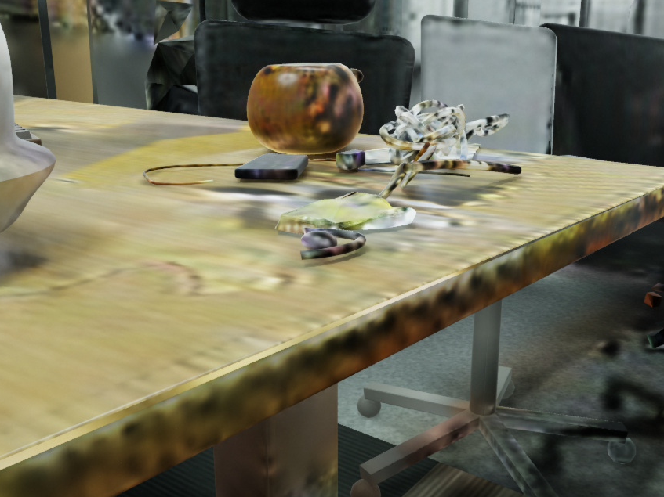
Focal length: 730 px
The depth of the phone @ x=276, y=171 is 0.557 meters.
The phone @ x=276, y=171 lies at a distance from the point at x=330, y=239 of about 0.199 meters.
The image puts the point at x=346, y=115 at a depth of 0.667 meters.
